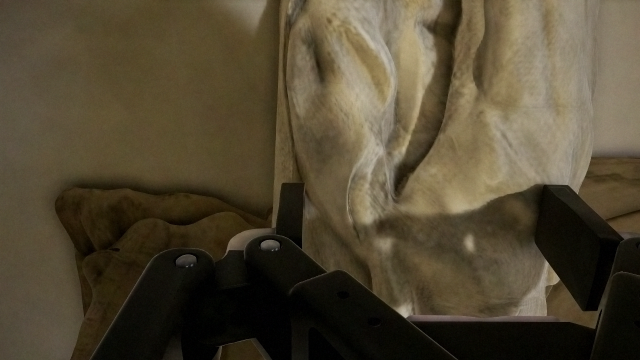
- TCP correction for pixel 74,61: 14.3 centimeters left and 3.3 centimeters up.
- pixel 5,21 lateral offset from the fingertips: 16.9 centimeters left.
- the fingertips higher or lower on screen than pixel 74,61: Lower.
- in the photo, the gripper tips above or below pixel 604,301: Above.
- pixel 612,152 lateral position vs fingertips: 10.5 centimeters right.
